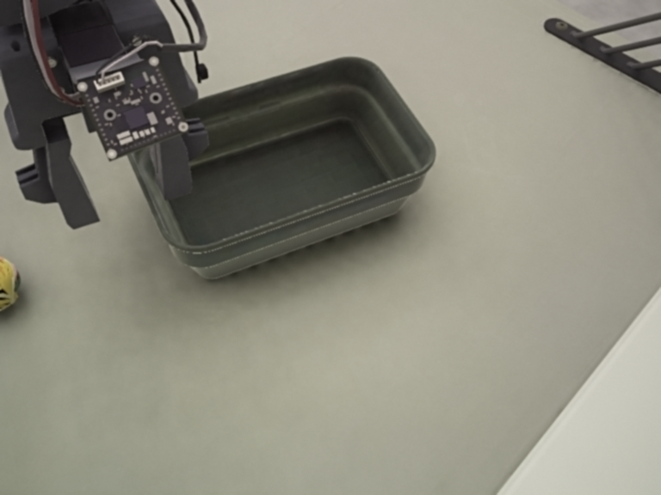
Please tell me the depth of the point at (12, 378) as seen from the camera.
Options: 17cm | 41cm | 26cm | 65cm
41cm

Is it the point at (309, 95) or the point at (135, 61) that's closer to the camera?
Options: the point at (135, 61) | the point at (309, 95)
the point at (135, 61)

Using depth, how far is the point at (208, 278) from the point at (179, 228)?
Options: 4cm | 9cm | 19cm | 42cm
4cm

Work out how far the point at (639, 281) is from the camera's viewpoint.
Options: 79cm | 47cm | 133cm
47cm

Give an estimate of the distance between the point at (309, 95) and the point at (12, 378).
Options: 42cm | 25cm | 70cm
25cm

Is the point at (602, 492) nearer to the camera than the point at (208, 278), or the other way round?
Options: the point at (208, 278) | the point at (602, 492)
the point at (602, 492)

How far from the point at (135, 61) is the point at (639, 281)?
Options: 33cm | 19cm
33cm

